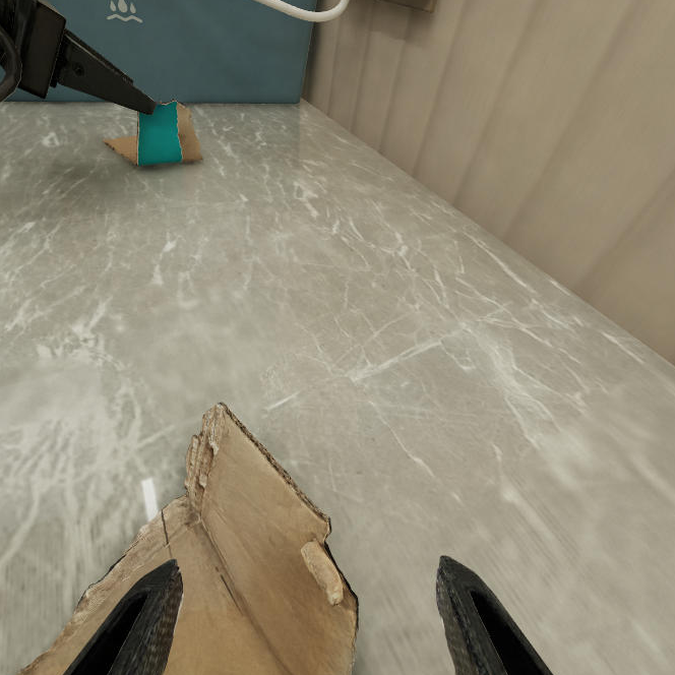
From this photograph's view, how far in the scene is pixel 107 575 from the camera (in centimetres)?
12.3

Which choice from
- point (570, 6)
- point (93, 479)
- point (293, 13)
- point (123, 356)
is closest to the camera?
point (93, 479)

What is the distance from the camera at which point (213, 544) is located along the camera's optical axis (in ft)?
0.444

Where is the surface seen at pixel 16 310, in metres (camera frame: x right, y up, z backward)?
(-0.185, 0.016, -0.204)

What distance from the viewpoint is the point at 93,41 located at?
0.424 metres

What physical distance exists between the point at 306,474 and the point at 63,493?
9.9cm

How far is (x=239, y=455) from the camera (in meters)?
0.120

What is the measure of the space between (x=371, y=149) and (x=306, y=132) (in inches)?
3.63

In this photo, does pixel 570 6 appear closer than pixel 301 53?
Yes

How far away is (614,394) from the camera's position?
239 millimetres

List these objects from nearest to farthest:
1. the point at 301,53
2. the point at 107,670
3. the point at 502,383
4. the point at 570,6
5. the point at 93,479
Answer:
1. the point at 107,670
2. the point at 93,479
3. the point at 502,383
4. the point at 570,6
5. the point at 301,53

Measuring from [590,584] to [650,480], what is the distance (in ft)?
0.248

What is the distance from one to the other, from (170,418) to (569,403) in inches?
8.83

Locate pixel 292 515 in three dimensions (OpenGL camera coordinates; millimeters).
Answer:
(-13, -51, -104)

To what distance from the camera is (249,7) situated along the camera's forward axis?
0.481 m

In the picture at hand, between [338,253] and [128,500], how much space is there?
224 mm

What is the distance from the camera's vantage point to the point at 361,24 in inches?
18.54

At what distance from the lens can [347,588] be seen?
92 millimetres

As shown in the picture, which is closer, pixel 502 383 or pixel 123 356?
pixel 123 356

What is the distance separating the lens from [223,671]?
0.368 ft

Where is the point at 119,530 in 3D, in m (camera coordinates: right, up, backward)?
(-0.084, -0.074, -0.137)

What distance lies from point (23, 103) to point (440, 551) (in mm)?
618

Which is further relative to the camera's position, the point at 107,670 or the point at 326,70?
the point at 326,70
